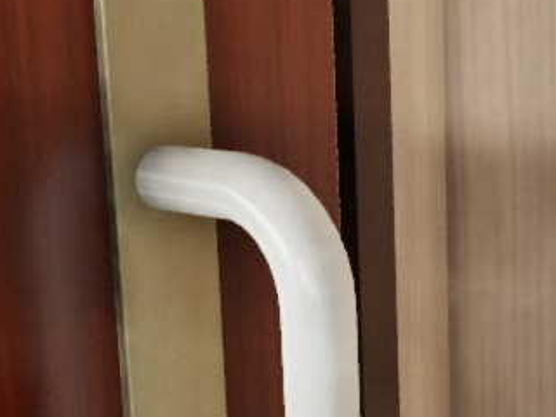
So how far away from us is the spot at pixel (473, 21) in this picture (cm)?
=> around 29.7 centimetres
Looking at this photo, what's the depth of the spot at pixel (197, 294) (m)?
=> around 0.180 metres
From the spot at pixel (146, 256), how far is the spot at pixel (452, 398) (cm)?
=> around 16.8 centimetres
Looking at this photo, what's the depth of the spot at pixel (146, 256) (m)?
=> around 0.174 metres
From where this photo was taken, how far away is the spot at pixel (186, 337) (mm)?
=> around 180 millimetres
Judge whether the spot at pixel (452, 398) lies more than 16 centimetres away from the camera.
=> yes
